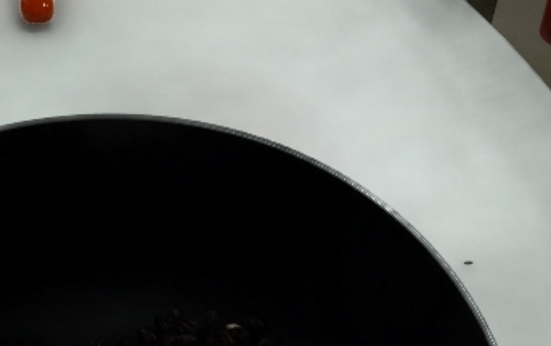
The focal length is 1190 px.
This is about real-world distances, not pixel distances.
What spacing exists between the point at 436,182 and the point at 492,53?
0.094 m

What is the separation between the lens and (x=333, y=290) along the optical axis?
43.6 centimetres

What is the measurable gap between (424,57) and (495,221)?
0.107m

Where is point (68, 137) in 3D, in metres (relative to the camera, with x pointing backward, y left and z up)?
(-0.415, 0.072, 0.012)

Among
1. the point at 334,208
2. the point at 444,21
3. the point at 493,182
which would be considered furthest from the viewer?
the point at 444,21

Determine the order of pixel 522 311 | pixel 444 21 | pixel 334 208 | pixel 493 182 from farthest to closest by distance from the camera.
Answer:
pixel 444 21
pixel 493 182
pixel 522 311
pixel 334 208

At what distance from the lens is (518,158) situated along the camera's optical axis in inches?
21.83

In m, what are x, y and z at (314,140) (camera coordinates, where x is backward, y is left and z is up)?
(-0.556, -0.018, 0.015)

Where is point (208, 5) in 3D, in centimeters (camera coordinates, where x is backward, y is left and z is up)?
(-61.6, 3.5, 8.6)

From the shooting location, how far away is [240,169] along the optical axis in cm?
41.9

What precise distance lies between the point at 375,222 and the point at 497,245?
138 millimetres

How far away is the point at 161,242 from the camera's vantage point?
457 mm

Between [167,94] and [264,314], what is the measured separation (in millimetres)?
149

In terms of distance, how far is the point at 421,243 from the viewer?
38.1 centimetres

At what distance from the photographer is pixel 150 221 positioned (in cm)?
44.9

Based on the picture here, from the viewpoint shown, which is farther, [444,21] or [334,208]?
[444,21]

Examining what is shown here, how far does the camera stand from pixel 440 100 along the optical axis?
0.577m

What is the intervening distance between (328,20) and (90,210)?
0.215 metres

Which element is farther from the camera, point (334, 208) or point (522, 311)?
point (522, 311)

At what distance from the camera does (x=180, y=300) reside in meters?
0.471

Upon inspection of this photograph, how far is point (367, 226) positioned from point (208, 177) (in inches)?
2.47

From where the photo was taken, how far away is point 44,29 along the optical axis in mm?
598
